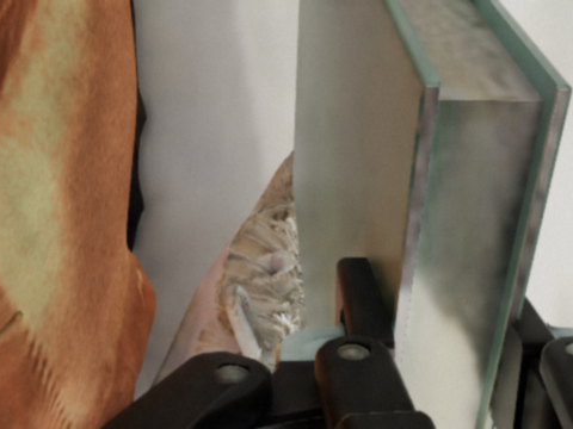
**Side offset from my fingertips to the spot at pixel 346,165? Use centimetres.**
left 1.2 cm

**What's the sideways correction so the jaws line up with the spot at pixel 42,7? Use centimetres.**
left 9.7 cm

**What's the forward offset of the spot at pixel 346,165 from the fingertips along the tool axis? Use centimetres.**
3.2 cm

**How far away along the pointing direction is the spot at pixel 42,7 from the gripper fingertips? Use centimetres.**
9.9 cm

